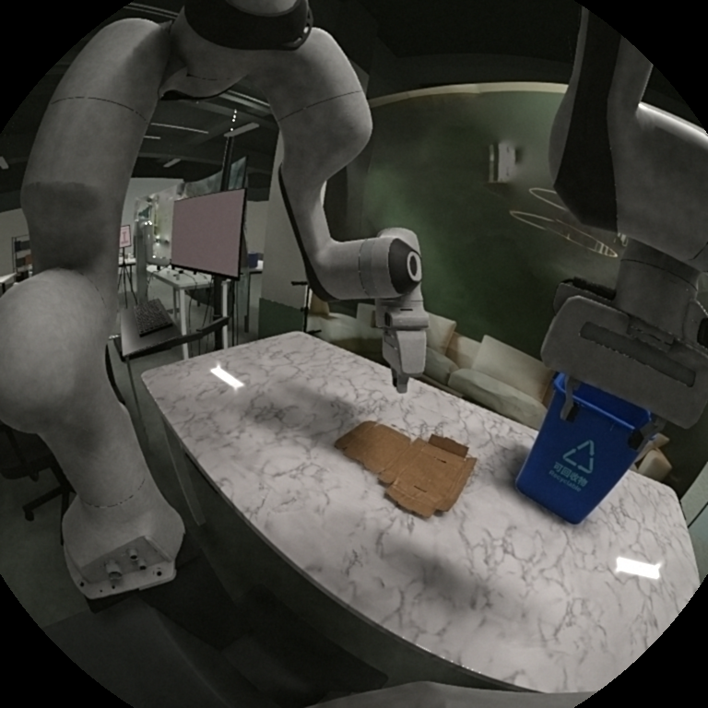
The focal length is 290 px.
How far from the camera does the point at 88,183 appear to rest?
119 millimetres

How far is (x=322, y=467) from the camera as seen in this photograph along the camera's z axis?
52.8 centimetres

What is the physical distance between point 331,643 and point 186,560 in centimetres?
66.0

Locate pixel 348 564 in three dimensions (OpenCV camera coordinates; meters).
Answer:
(-0.009, 0.308, 0.342)

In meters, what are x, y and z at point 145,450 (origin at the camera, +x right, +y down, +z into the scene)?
(-1.195, 0.551, 1.276)

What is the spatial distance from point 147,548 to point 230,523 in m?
0.984

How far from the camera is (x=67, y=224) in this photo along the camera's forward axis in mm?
131

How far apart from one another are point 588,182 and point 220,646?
109.4 cm

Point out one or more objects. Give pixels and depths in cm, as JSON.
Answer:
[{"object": "brown flattened cardboard", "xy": [376, 451], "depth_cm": 58.4}, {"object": "keyboard", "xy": [153, 319], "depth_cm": 89.4}]

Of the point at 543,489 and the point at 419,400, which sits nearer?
the point at 543,489

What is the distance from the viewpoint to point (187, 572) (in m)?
0.302

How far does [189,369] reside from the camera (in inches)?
31.03

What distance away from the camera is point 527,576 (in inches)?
12.14

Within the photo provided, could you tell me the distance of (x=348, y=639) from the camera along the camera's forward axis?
64.4 cm

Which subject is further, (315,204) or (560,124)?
(315,204)

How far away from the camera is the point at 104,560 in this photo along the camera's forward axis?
192mm

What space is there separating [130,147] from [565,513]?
83.2 centimetres

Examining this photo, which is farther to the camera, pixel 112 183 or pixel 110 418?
pixel 110 418
